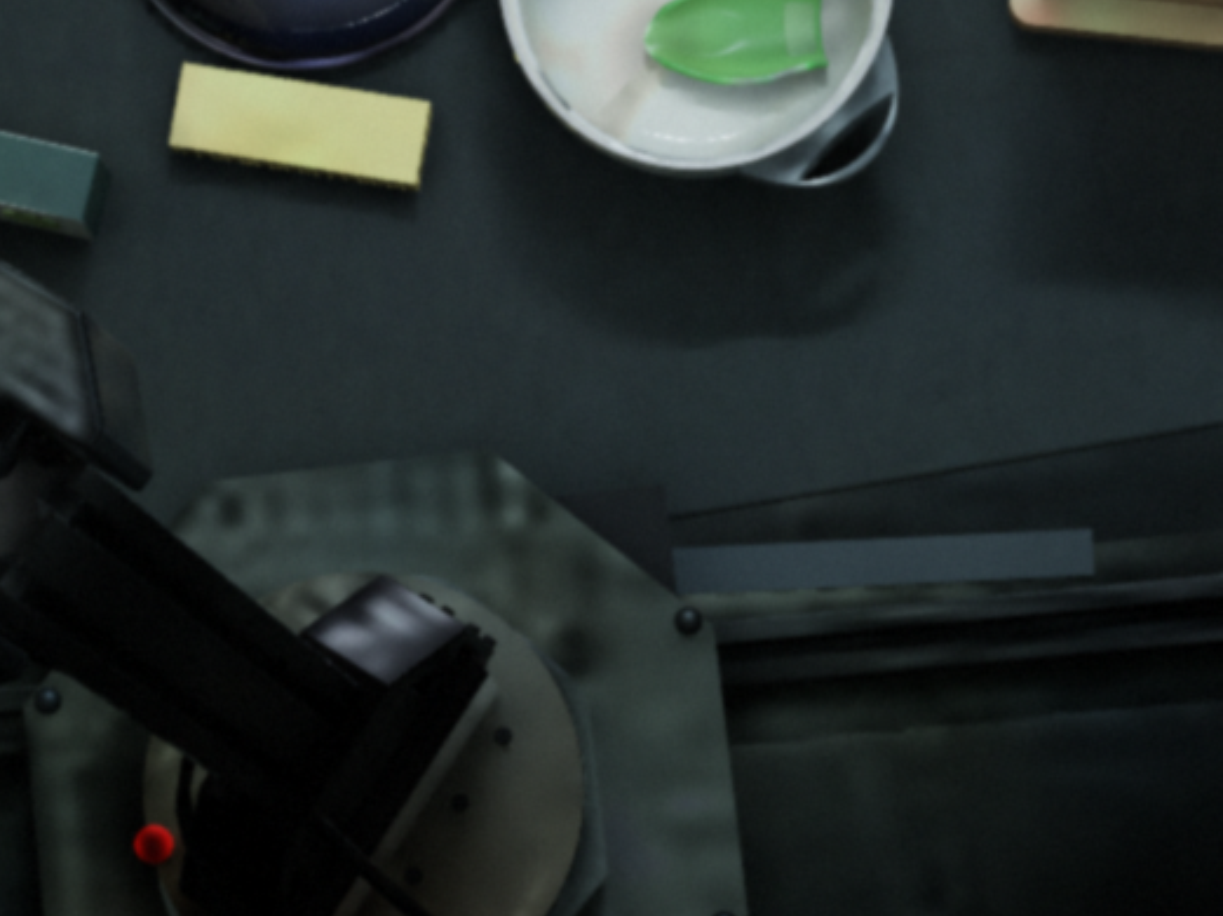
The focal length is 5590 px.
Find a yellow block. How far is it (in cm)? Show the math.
Location: (219, 109)
Opposite edges: (176, 106), (424, 146)
Apparent size = √((424 − 176)² + (146 − 106)²) = 251 px
Actual size ≈ 7.6 cm
Depth = focal length × actual size ÷ apparent size = 5590 × 7.6 ÷ 251 = 169.3 cm
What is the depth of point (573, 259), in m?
1.691
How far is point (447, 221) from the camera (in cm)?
169.5
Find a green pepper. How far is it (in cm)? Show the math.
Location: (745, 24)
Opposite edges: (645, 35), (821, 24)
Apparent size = √((821 − 645)² + (35 − 24)²) = 176 px
Actual size ≈ 5.3 cm
Depth = focal length × actual size ÷ apparent size = 5590 × 5.3 ÷ 176 = 168.3 cm
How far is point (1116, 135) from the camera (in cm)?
168.9
